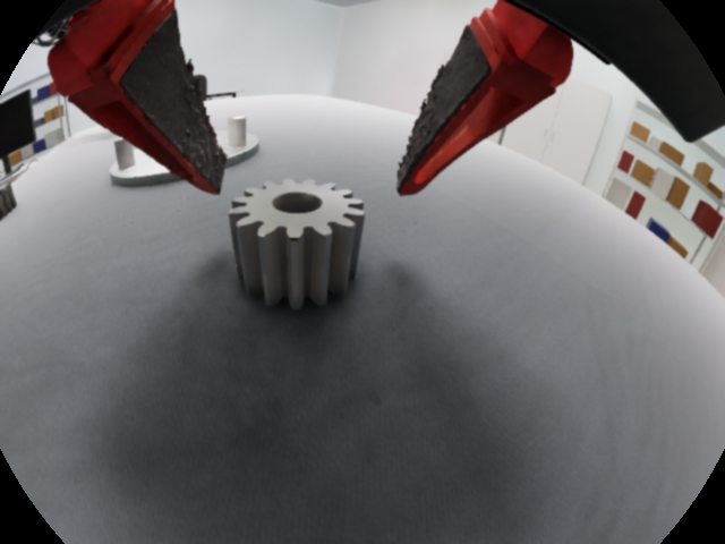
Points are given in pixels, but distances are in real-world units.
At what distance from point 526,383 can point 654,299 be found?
6.82 inches

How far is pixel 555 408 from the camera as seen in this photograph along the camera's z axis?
0.06 meters

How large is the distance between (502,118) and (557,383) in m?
0.08

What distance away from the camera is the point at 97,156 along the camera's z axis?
204mm

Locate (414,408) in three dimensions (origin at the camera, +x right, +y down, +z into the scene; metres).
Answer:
(0.013, 0.033, 0.062)

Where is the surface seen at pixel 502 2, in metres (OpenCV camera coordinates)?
(0.027, -0.051, 0.030)

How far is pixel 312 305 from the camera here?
0.08 metres

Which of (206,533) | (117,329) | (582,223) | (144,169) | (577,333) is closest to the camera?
(206,533)

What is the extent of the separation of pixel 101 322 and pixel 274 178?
0.424ft

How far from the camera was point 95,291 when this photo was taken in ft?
0.23

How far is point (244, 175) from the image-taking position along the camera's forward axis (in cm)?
16.3

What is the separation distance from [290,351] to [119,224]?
12.1 cm

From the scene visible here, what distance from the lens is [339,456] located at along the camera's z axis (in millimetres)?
50

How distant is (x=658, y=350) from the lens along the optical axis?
0.271 ft

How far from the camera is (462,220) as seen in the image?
0.15 m

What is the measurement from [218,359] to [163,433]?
0.03 metres

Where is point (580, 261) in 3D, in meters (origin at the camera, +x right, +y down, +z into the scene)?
(0.140, -0.007, 0.140)

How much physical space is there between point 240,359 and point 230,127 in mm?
186

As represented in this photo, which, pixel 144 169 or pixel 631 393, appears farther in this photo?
pixel 144 169

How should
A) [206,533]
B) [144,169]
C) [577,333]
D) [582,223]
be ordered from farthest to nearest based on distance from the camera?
[582,223] → [144,169] → [577,333] → [206,533]

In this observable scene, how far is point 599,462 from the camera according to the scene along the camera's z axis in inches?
1.80

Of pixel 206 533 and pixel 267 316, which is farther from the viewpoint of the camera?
pixel 267 316
